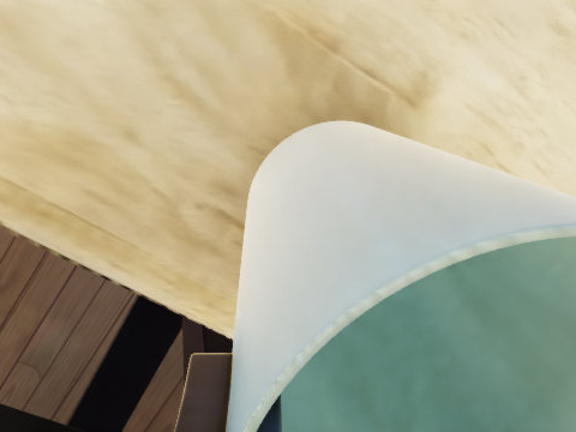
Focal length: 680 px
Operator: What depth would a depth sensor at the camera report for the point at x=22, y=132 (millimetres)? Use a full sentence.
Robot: Along the camera's viewing axis, the point at x=22, y=132 is 216mm out.
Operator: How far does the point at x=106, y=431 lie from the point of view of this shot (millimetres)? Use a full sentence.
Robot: Relative to the camera, the point at x=106, y=431 sits at a depth of 1186mm.
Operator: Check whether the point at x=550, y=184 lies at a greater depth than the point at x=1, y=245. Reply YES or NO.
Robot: NO
